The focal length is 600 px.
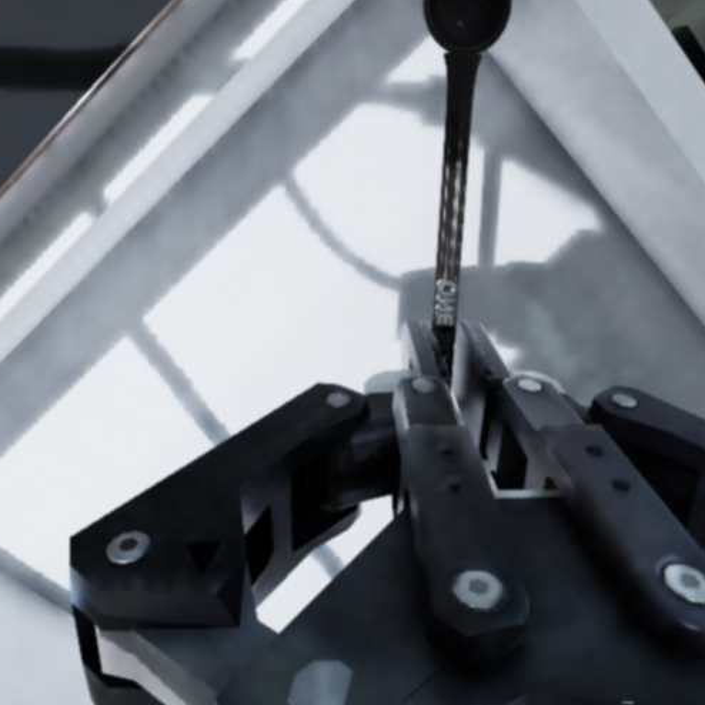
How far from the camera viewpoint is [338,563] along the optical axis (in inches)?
11.53

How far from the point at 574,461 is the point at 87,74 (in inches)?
3.97

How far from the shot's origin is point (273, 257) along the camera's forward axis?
0.231m

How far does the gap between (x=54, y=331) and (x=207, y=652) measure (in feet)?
0.639

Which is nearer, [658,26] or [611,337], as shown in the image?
[658,26]

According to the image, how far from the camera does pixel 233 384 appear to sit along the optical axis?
0.253 metres

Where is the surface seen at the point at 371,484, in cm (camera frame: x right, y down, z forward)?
(0.4, 2.6, 12.4)

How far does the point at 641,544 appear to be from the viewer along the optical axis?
0.079 m

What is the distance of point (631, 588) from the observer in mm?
76

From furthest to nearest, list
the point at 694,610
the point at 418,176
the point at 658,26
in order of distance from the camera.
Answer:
the point at 418,176 → the point at 658,26 → the point at 694,610

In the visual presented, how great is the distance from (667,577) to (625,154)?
0.131 m

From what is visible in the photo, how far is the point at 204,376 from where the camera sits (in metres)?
0.251

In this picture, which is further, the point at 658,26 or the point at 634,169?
the point at 634,169

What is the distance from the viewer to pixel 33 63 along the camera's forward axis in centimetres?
9.7

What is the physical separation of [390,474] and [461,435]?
28 millimetres

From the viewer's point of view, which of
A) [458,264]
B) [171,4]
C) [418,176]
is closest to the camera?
[171,4]

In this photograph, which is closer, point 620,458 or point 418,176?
point 620,458

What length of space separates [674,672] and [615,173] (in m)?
0.160

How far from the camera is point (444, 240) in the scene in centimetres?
15.5

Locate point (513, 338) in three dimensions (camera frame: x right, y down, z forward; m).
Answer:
(0.068, -0.006, 0.248)

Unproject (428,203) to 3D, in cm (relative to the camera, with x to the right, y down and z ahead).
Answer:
(3.0, -5.8, 22.4)

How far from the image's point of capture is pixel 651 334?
0.819 feet

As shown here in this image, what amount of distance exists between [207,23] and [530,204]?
146 millimetres
